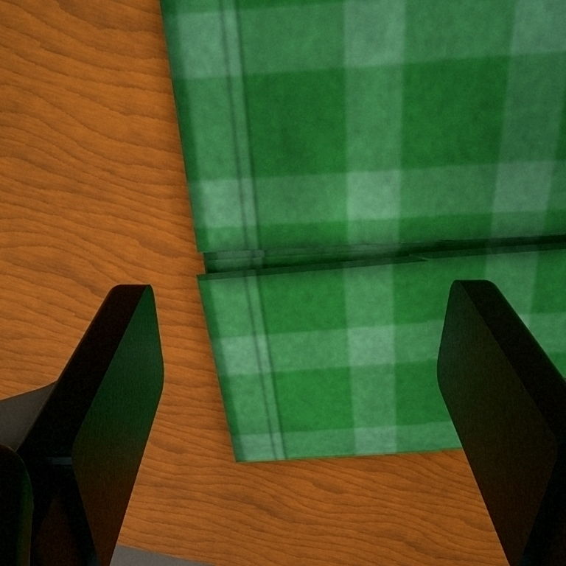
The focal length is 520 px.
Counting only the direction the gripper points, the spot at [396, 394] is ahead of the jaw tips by 5.3 cm.
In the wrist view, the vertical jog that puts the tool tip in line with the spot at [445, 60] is 3.7 cm up.
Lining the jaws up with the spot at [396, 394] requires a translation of 3.4 cm to the right and 6.4 cm down.
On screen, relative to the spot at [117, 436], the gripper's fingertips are higher.
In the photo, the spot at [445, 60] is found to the right of the gripper.
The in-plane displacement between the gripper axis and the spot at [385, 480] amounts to 3.6 cm to the right and 11.3 cm down.
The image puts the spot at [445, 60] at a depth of 12.6 cm.
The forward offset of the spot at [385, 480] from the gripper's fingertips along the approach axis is 6.0 cm.
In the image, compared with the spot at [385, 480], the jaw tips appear higher.
